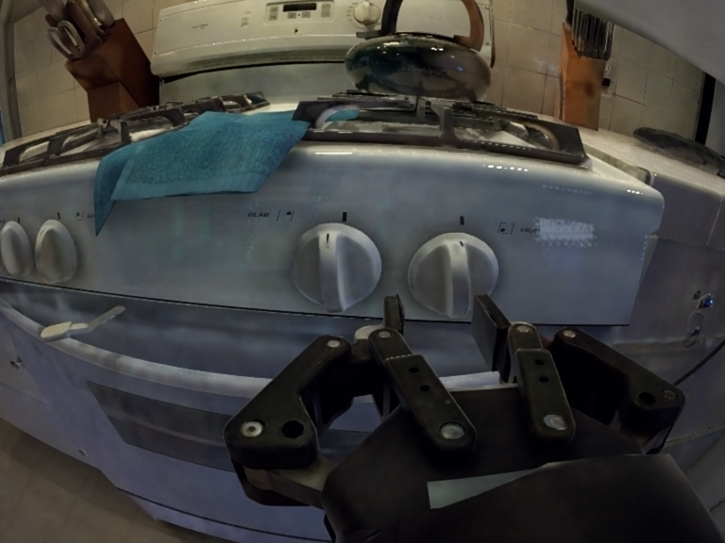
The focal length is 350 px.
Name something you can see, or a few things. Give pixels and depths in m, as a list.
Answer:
- dark green kettle (418, 72): 0.389 m
- stove knob (447, 263): 0.201 m
- blue towel (218, 145): 0.189 m
- orange brown knife block (591, 63): 0.460 m
- burner grate (571, 145): 0.247 m

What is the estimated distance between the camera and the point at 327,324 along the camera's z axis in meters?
0.258

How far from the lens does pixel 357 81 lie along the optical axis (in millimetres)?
450

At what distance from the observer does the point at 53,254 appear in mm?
219

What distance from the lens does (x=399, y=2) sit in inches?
17.65

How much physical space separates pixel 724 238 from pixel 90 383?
2.471 feet

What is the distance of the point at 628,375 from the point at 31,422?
1218mm

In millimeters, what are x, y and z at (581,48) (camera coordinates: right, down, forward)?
(379, -386, 441)

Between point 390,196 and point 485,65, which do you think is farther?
point 485,65

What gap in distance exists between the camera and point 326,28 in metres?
0.579

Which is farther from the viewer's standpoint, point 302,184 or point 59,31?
point 59,31

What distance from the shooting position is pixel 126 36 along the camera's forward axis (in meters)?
0.521

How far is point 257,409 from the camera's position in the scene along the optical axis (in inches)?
3.36

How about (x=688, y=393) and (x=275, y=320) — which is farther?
(x=688, y=393)

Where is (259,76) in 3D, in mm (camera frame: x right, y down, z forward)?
(-225, -425, 667)

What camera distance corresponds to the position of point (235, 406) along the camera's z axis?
1.041 feet

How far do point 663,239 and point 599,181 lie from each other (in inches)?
6.45

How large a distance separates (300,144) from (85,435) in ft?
1.893
